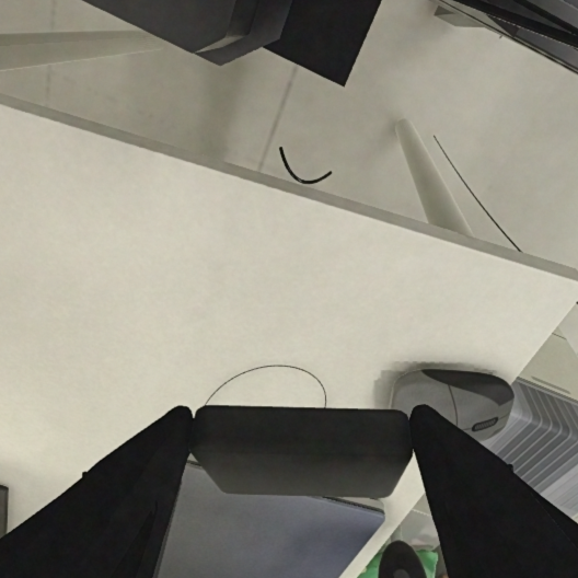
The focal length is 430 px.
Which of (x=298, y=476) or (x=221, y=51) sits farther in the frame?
(x=221, y=51)

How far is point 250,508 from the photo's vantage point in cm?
45.8

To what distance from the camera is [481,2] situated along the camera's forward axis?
0.133 meters

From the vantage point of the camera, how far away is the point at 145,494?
8.9cm

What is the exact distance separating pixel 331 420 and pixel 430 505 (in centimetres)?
3.0

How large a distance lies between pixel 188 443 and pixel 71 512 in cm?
3.3

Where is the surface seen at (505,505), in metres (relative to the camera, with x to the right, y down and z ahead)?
(0.039, 0.039, 0.076)

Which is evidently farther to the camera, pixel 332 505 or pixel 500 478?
pixel 332 505

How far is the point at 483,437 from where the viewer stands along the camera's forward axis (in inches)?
13.68

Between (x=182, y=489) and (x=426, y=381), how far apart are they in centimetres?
28.6

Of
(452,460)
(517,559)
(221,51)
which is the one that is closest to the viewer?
(517,559)

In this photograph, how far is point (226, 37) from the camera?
0.551ft

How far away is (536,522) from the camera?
0.072m

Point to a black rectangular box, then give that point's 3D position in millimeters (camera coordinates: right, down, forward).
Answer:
(314, 460), at (7, 43, 107)

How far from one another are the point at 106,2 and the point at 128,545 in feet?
0.596

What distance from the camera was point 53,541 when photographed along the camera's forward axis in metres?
0.072

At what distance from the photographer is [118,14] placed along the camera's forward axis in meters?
0.166

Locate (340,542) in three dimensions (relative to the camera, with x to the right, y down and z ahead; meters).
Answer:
(0.058, 0.278, 0.470)
